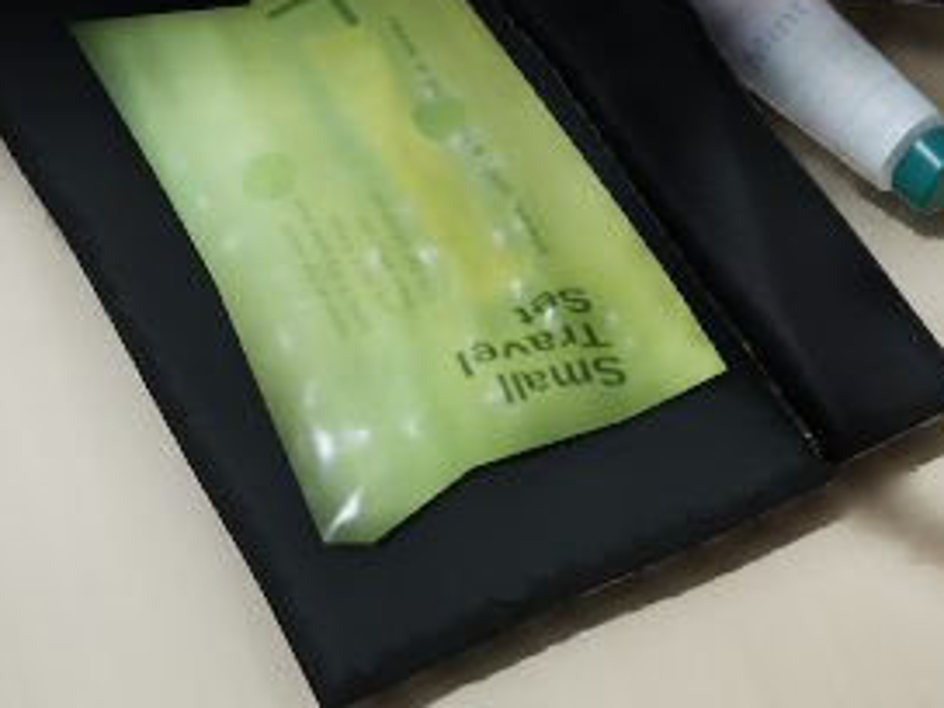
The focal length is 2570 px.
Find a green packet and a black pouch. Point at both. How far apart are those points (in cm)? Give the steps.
Green packet: at (390, 345), depth: about 36.1 cm
Black pouch: at (383, 622), depth: about 34.4 cm
Offset in the image plane: about 3.9 cm
Depth offset = 36.1 - 34.4 = 1.7 cm
Total distance = sqrt(offset in the image plane^2 + depth offset^2) = sqrt(3.9^2 + 1.7^2) = 4.3 cm
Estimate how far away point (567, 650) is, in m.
0.359
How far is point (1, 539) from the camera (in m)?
0.351
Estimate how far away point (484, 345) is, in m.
0.363
